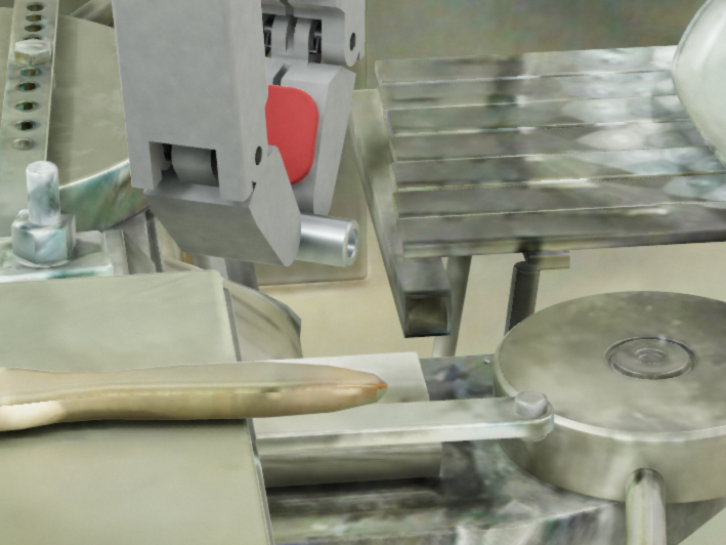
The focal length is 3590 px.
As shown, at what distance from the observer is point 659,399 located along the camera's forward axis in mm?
1140

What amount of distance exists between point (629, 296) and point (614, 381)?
0.060 meters

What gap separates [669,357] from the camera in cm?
116.3

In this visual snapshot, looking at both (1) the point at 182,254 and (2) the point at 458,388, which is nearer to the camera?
(2) the point at 458,388

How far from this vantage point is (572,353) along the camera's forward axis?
116.7 centimetres

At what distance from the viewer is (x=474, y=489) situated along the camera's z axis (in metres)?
1.143

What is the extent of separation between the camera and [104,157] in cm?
137.6

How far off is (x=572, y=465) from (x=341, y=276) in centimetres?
198.8

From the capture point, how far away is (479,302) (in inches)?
121.59

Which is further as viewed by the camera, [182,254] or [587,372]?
[182,254]

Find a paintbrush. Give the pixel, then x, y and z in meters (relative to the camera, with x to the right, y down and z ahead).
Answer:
(181,386), at (-0.044, 0.027, 0.864)

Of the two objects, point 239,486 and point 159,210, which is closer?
point 239,486

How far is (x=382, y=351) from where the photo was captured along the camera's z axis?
301.0 cm

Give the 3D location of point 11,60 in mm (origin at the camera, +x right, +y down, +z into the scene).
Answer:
(-140, -84, 1428)

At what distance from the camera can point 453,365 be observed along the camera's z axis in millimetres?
1217

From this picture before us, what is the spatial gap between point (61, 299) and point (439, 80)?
91.8cm

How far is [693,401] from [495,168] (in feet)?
1.985

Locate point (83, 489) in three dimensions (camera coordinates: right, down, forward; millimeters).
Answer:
(-65, 51, 841)
